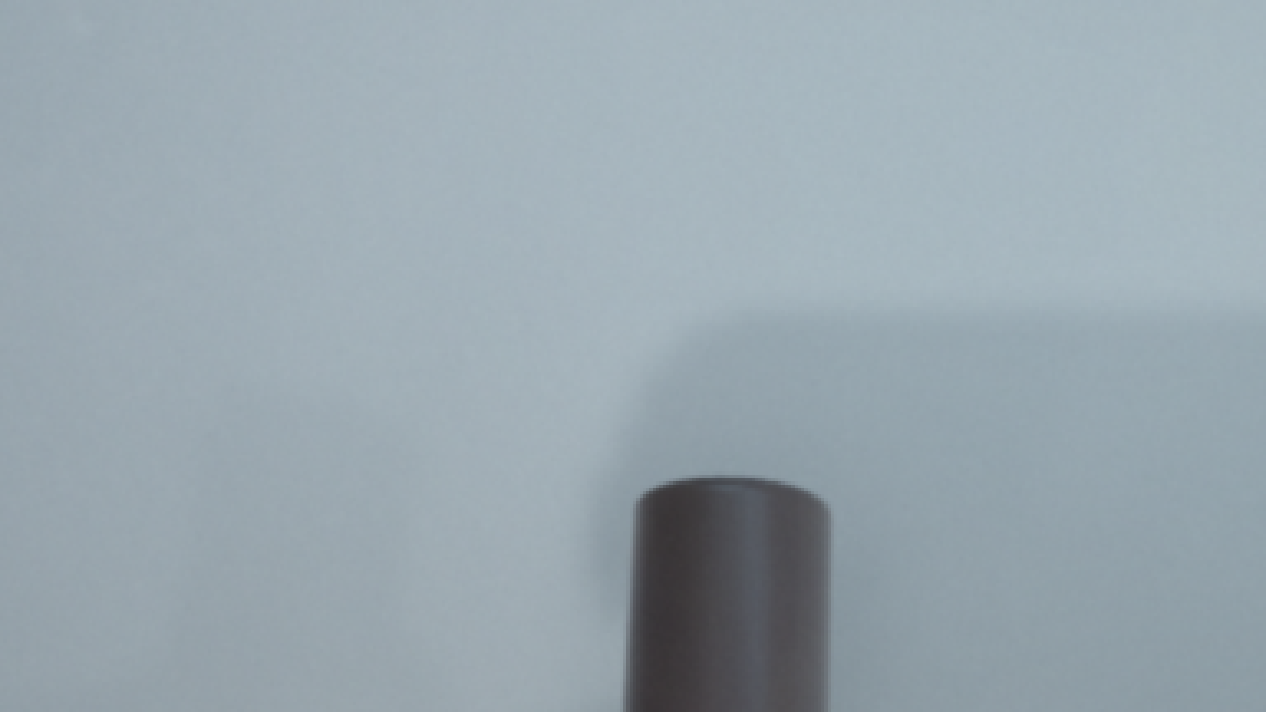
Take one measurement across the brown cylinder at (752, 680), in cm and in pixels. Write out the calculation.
Real span ≈ 1.2 cm
Opposite edges: (623, 679), (830, 682)
Span in the image = √((830 - 623)² + (682 - 679)²) = 207 px
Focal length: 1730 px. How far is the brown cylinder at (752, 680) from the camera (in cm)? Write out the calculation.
Distance from the camera = focal length × real span / span in the image = 1730 × 1.2 / 207 = 10.0 cm
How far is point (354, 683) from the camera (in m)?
0.148
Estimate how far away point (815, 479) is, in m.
0.155
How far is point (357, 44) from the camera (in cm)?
17.0
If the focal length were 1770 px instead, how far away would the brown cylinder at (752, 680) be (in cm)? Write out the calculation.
Distance from the camera = focal length × real span / span in the image = 1770 × 1.2 / 207 = 10.3 cm
